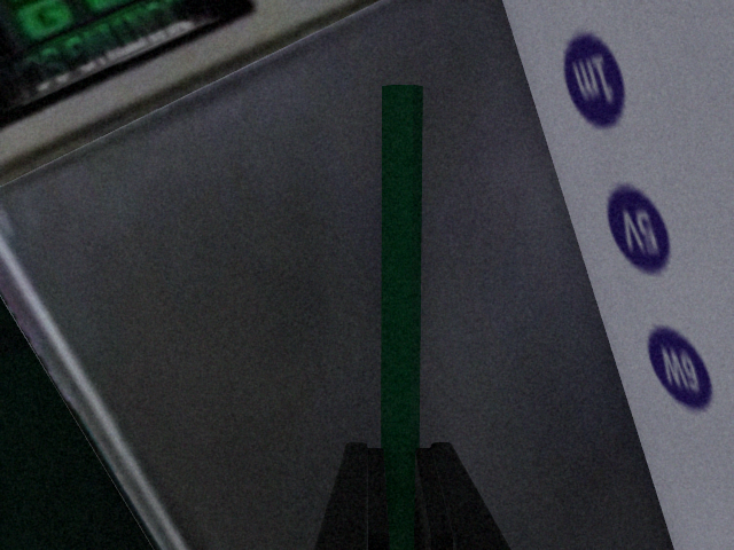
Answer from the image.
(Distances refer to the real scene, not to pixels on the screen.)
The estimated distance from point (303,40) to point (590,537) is 14.4 centimetres.
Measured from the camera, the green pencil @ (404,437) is 15.0 centimetres away.
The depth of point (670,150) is 15.9 centimetres.
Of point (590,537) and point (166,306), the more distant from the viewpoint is point (590,537).
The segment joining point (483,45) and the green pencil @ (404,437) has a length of 9.8 centimetres.
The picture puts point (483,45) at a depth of 19.4 centimetres.
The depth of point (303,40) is 18.3 centimetres.
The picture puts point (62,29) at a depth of 19.4 centimetres.
